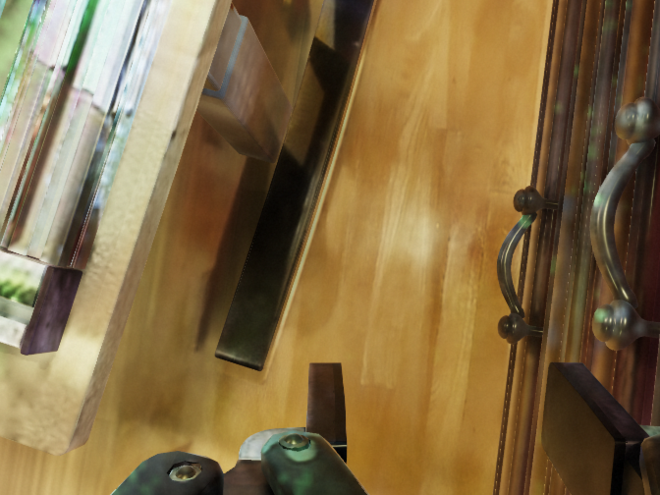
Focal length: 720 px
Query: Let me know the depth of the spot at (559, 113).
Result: 45.7 centimetres.
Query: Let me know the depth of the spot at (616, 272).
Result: 26.4 centimetres.
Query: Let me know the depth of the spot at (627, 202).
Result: 30.0 centimetres.
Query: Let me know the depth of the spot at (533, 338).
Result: 44.3 centimetres.
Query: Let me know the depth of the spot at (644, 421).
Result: 27.4 centimetres.
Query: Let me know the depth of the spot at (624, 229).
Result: 29.9 centimetres.
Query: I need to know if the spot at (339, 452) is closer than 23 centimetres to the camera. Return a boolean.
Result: True
